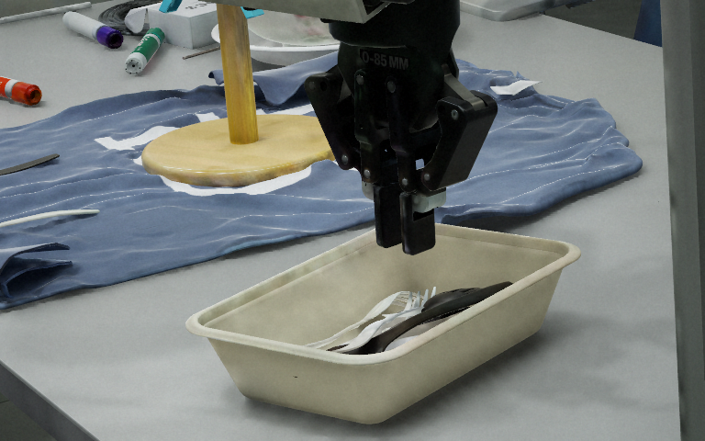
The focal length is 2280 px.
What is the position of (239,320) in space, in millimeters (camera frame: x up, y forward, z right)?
(-59, 1338, -67)

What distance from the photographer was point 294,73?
6.441 ft

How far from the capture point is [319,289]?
4.570 feet

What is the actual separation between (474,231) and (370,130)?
15.1cm

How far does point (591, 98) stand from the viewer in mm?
1849

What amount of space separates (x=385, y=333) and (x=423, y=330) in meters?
0.029

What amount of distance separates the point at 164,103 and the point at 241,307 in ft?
2.120

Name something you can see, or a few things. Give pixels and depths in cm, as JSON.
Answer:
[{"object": "green marker", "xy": [133, 62], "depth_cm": 210.2}, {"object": "wooden mug tree", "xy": [240, 151], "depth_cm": 177.2}, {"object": "white plastic utensil", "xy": [368, 331], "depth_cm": 132.1}]

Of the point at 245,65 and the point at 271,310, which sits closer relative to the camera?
the point at 271,310

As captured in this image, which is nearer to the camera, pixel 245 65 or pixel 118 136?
pixel 245 65

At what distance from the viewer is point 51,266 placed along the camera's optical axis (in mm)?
1573

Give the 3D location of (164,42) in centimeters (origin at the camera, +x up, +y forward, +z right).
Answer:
(17.4, 222.5, -18.4)

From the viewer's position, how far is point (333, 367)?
1.246 metres

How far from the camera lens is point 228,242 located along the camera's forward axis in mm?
1582

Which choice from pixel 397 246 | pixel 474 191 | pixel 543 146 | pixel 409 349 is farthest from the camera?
pixel 543 146

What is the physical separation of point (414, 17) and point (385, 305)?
22.0 centimetres

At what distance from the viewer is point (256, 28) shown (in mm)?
2097

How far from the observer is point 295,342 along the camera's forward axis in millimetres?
1367
